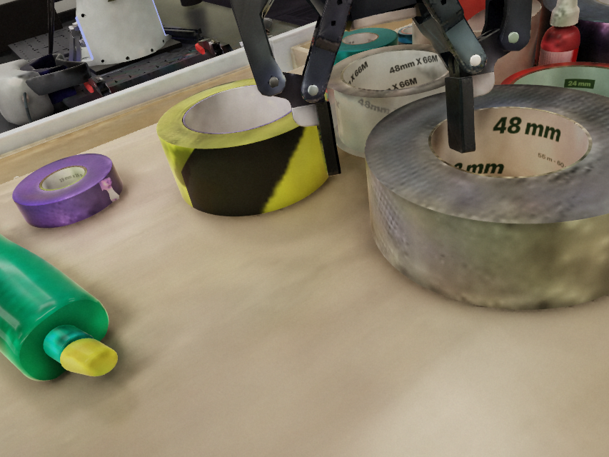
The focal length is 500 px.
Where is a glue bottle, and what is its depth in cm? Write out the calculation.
Location: (552, 47)
Opposite edges: (558, 27), (559, 62)
Apparent size = sqrt((559 - 558)**2 + (62 - 27)**2) = 35 px
True size ~ 2.5 cm
Depth = focal length * true size / apparent size = 500 * 2.5 / 35 = 35.7 cm
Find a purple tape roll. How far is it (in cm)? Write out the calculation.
Location: (98, 186)
Opposite edges: (21, 214), (114, 167)
Apparent size = sqrt((114 - 21)**2 + (214 - 167)**2) = 104 px
True size ~ 7.0 cm
Depth = focal length * true size / apparent size = 500 * 7.0 / 104 = 33.7 cm
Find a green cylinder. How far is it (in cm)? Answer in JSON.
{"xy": [53, 308], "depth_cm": 22.4}
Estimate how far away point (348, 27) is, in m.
0.237
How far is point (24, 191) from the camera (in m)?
0.353
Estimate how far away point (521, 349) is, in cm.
20.4
